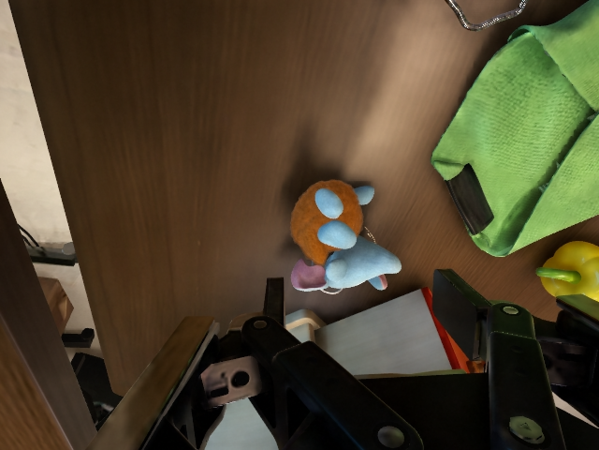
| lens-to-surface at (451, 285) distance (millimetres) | 144 |
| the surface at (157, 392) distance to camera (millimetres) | 82 |
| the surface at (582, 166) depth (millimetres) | 216 |
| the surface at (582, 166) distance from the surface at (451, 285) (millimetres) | 140 |
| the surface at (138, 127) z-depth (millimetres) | 194 |
